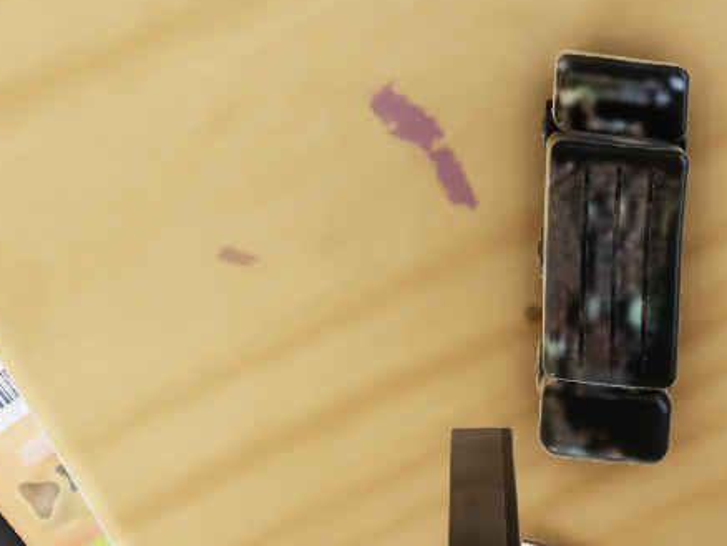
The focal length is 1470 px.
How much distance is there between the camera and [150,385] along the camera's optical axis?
0.272 metres

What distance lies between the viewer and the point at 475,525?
13.8 cm

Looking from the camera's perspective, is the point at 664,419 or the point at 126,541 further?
the point at 126,541

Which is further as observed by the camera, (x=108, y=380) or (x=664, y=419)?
(x=108, y=380)

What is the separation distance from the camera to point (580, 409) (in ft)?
0.798

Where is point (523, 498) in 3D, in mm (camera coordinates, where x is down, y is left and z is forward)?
(42, -30, 271)

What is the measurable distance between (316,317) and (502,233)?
37 millimetres

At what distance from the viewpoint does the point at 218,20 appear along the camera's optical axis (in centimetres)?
25.8

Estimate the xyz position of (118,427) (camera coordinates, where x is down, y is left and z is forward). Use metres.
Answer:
(0.028, 0.045, 0.274)

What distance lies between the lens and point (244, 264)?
266 millimetres

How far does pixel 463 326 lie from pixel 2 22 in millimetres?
97

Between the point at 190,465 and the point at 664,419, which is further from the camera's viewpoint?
the point at 190,465

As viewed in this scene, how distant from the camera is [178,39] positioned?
25.9 centimetres

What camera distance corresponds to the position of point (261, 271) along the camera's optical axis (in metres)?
0.266

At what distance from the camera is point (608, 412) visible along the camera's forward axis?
0.243 m

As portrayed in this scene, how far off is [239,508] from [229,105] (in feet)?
0.245

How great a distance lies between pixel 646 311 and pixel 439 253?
4.1cm
